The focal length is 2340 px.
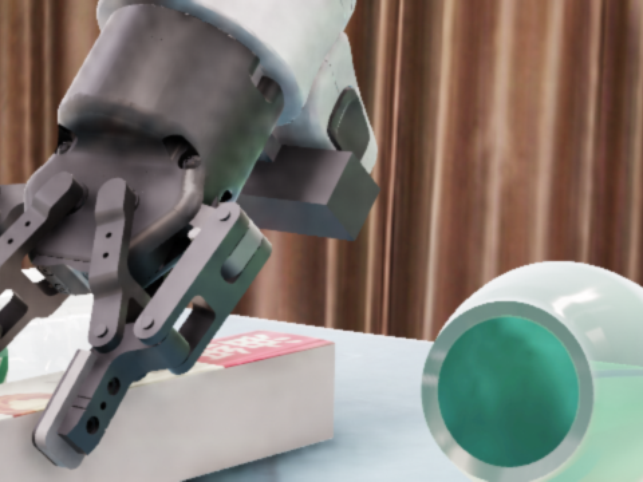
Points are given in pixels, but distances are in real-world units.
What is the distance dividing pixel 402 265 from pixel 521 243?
0.263 ft

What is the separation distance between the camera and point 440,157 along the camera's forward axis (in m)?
1.498

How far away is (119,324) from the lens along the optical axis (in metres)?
0.819

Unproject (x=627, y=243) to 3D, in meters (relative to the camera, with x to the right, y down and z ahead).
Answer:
(0.193, 0.001, 1.478)

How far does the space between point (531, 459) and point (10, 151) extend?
90.8cm

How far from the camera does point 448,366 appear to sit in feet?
2.649

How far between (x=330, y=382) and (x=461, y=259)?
1.831 feet

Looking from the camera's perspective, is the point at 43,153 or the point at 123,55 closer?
the point at 123,55

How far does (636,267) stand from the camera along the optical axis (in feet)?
4.843

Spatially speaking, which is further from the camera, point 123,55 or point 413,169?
point 413,169

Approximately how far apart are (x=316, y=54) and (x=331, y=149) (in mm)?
47

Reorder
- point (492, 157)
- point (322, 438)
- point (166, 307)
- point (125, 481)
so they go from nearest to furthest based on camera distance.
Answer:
point (166, 307), point (125, 481), point (322, 438), point (492, 157)

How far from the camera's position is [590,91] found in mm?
1471

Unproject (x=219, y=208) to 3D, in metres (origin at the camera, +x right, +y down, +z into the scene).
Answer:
(-0.036, -0.012, 0.827)

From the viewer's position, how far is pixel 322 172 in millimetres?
909

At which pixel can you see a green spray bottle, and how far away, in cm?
[620, 375], 79.6 cm

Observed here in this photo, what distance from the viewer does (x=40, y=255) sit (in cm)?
86.0

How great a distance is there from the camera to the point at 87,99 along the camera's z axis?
85.7 centimetres
